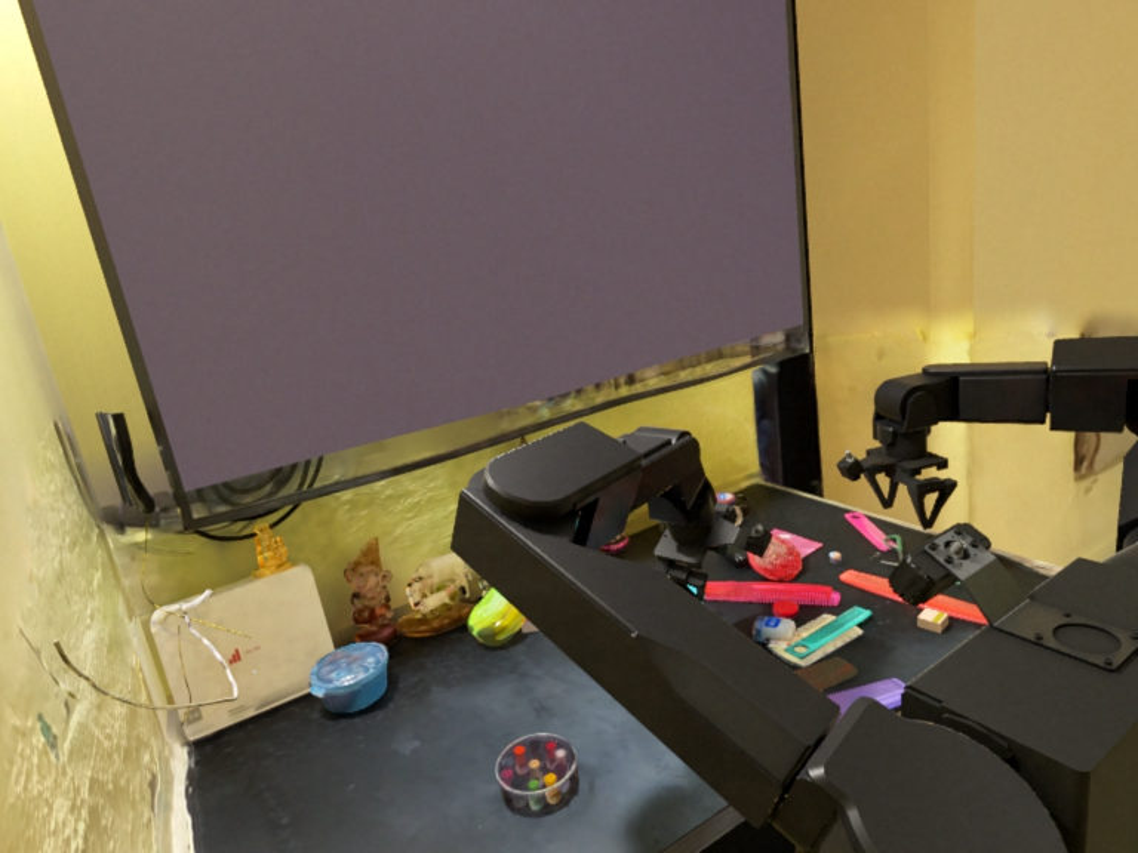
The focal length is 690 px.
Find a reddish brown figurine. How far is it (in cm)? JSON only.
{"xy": [377, 631], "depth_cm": 103.8}
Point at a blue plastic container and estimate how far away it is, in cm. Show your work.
Location: (372, 662)
Endpoints: (309, 676), (386, 661)
Size in the image = √((386 - 309)² + (676 - 661)²) = 78 px
Physical size ≈ 10.1 cm
Depth = focal length × physical size / size in the image = 690 × 10.1 / 78 = 89.3 cm
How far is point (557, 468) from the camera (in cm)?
60.6
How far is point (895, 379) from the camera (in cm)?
99.6
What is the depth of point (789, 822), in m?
0.427
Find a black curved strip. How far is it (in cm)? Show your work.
Location: (123, 440)
Endpoints: (112, 413), (149, 515)
Size in the image = √((149 - 112)² + (515 - 413)²) = 109 px
Physical size ≈ 12.5 cm
Depth = focal length × physical size / size in the image = 690 × 12.5 / 109 = 79.1 cm
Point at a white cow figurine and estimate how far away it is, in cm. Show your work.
Location: (436, 600)
Endpoints: (421, 563), (444, 630)
Size in the image = √((444 - 421)² + (630 - 563)²) = 71 px
Physical size ≈ 10.8 cm
Depth = focal length × physical size / size in the image = 690 × 10.8 / 71 = 105.0 cm
